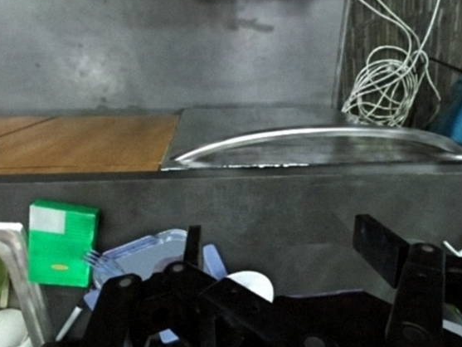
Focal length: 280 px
Whether the green box at <57, 263> is to the gripper's right. (Y/N)
N
Operator check: the spot at <412, 193> left or right of TCP?
Going by the photo, right.
sideways offset the spot at <104, 194> vs gripper
19.0 centimeters left.
